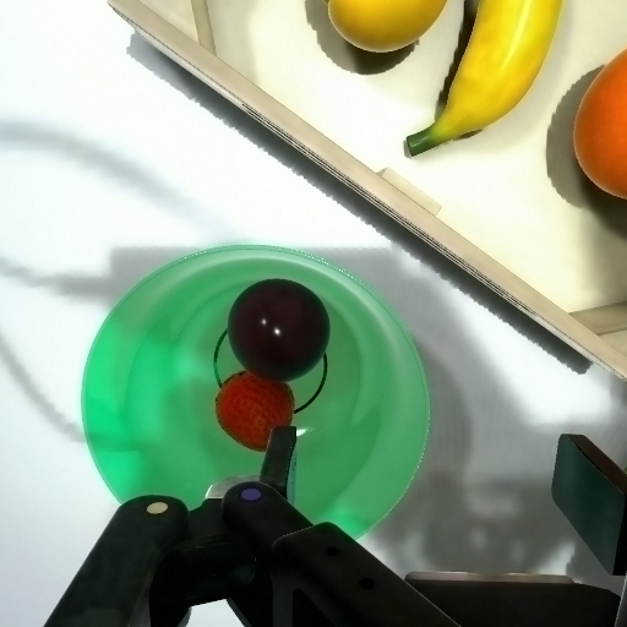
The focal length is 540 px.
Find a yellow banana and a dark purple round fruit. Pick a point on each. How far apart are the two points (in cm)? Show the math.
Yellow banana: at (518, 41), depth ≈ 23.4 cm
Dark purple round fruit: at (277, 317), depth ≈ 25.1 cm
Offset in the image plane ≈ 16.0 cm
Depth offset = 25.1 - 23.4 = 1.7 cm
Total distance = sqrt(offset in the image plane^2 + depth offset^2) = sqrt(16.0^2 + 1.7^2) = 16.1 cm
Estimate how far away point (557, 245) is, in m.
0.297
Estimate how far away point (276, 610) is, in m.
0.097
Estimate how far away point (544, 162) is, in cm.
28.5
